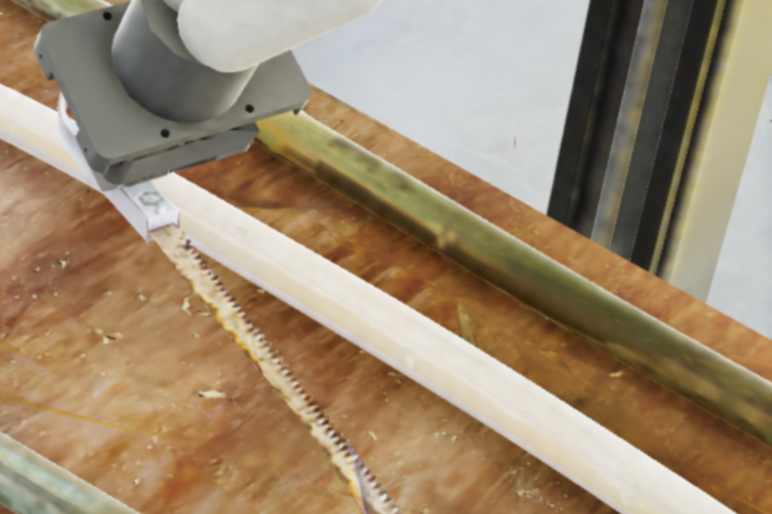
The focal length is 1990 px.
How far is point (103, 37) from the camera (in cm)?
81.6
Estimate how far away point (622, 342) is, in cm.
94.6
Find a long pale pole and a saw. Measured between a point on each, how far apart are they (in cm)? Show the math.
Long pale pole: pixel (260, 245), depth ~ 95.9 cm
Saw: pixel (152, 203), depth ~ 88.5 cm
Difference across the image ~ 5.0 cm
Depth difference = 95.9 - 88.5 = 7.4 cm
Total distance = sqrt(difference across the image**2 + depth difference**2) = sqrt(5.0**2 + 7.4**2) = 8.9 cm
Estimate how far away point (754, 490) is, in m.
0.906
